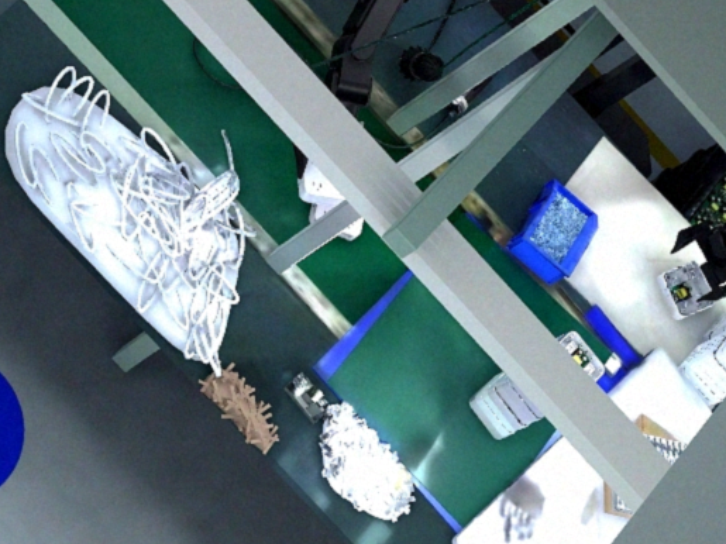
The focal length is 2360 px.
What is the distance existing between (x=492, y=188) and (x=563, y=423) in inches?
53.38

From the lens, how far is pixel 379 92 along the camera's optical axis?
170.22 inches

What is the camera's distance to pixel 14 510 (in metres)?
4.52

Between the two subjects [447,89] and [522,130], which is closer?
[522,130]

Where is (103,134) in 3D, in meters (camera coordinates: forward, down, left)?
(3.990, -0.232, 0.439)

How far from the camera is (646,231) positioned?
14.798ft

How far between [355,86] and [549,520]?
84.4cm

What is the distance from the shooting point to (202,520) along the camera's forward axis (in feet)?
15.40

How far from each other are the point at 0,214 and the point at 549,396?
75.57 inches

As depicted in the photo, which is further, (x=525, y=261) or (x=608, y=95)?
(x=608, y=95)

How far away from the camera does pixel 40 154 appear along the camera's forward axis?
3933 millimetres

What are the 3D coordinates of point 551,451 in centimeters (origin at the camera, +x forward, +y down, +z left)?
(423.9, 32.3, -33.9)

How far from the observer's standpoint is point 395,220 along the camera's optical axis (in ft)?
9.91

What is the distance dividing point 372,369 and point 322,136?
3.890 ft

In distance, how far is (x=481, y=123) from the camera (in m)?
3.49

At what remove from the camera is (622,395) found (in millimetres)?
4346

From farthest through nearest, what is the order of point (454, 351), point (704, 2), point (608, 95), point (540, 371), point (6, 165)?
point (608, 95) → point (454, 351) → point (6, 165) → point (704, 2) → point (540, 371)
